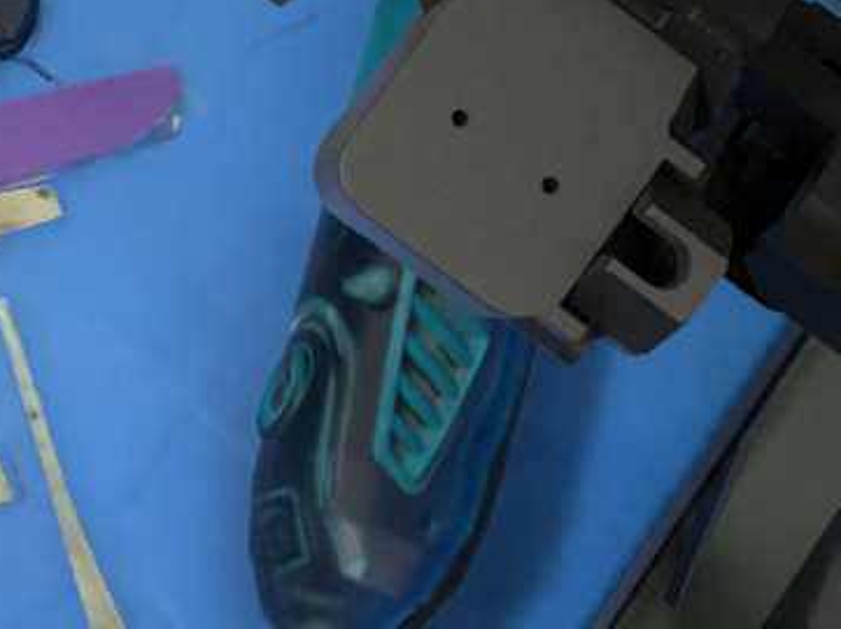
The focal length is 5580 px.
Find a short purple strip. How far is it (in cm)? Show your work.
Position in the image: (47, 131)
Edge pixels: (36, 93), (58, 174)
Apparent size = √((58 − 36)² + (174 − 93)²) = 84 px
Actual size ≈ 1.9 cm
Depth = focal length × actual size / apparent size = 5580 × 1.9 / 84 = 126.2 cm
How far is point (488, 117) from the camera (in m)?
0.986
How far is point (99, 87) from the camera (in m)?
1.191
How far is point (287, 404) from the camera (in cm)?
112.7
